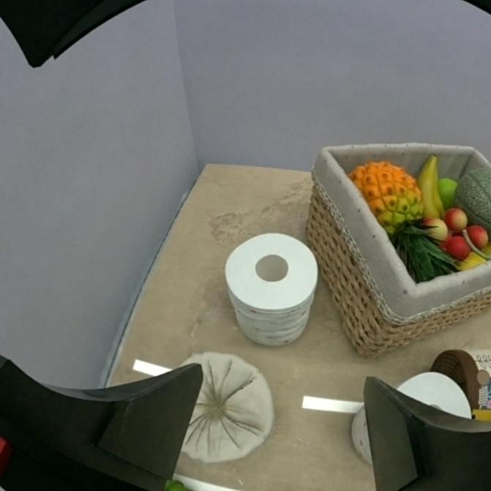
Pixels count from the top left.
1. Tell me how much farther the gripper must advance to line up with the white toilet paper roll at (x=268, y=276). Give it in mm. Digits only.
218
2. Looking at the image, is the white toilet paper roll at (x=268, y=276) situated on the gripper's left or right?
left
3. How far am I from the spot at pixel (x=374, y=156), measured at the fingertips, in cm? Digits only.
36.9
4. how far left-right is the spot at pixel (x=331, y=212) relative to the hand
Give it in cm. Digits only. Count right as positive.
4.1
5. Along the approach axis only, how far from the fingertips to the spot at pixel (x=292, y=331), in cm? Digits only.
16.8
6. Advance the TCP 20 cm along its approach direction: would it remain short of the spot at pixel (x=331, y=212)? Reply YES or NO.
YES.
